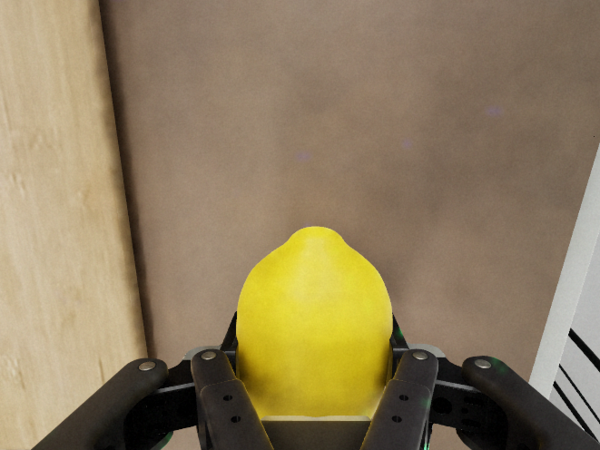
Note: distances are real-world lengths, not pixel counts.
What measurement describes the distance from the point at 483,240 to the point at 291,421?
0.500 feet

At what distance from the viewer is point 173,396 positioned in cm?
12.8

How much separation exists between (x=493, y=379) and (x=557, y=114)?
145mm

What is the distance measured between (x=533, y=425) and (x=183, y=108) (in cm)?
18.8

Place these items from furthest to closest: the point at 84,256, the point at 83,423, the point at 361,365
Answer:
the point at 84,256 > the point at 361,365 > the point at 83,423

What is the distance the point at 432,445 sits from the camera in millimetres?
247

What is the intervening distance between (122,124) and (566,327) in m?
0.26

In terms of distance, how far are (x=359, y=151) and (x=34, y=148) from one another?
155mm

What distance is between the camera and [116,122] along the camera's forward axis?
0.20m

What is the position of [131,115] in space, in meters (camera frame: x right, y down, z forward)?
(-0.083, -0.054, 0.204)

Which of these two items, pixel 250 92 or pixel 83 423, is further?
pixel 250 92

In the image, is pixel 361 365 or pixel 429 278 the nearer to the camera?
pixel 361 365

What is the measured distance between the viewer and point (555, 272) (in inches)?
8.58

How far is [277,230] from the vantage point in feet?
0.71

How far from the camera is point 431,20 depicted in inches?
7.49

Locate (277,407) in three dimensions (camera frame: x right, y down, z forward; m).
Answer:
(-0.008, 0.062, 0.138)

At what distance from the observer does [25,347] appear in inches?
8.69

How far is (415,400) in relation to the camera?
0.10m

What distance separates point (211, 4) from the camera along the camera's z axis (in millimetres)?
191

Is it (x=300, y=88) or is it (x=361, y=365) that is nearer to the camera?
(x=361, y=365)

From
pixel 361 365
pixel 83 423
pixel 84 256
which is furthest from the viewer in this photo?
pixel 84 256

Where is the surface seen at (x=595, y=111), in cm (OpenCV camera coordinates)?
(14.4, -5.6, 19.8)

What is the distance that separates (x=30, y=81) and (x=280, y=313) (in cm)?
15.8
